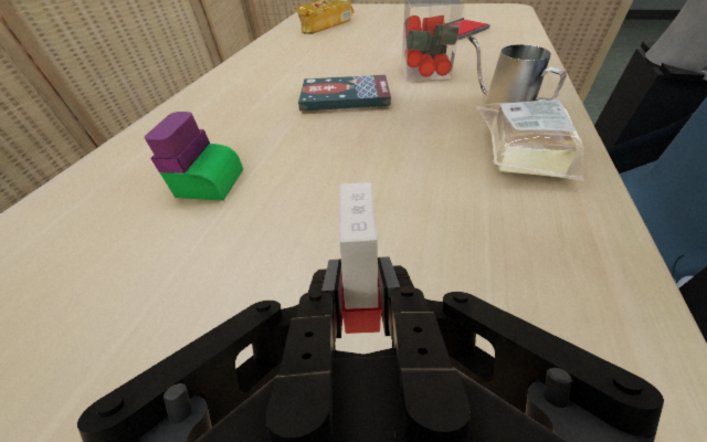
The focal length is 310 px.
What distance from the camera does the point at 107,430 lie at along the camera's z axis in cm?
6.6

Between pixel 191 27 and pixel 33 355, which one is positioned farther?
pixel 191 27

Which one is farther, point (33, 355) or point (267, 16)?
point (267, 16)

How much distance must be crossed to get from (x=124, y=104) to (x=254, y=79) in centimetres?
60.2

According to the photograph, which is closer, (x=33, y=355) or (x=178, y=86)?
(x=33, y=355)

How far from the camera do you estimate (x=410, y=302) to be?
11.0 cm

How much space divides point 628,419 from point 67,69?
46.60 inches

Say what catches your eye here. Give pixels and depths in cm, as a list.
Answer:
- purple toy block (178, 140): 33.0 cm
- silver metal container (517, 65): 41.4 cm
- bread (547, 136): 33.6 cm
- green toy block (218, 161): 36.2 cm
- gold biscuit packet (333, 16): 82.6 cm

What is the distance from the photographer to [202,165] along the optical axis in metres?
0.35

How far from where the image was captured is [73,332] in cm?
25.8

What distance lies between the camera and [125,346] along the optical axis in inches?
9.71

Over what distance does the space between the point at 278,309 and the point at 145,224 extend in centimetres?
31.1

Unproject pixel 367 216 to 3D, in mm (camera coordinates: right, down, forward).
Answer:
(5, -2, 118)

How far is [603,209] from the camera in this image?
0.32m

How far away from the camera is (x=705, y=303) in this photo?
36.0 cm

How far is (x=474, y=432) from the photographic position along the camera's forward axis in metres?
0.06

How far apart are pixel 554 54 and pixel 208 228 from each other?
71.7cm

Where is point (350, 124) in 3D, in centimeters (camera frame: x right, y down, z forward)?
(-0.4, -14.7, 47.3)
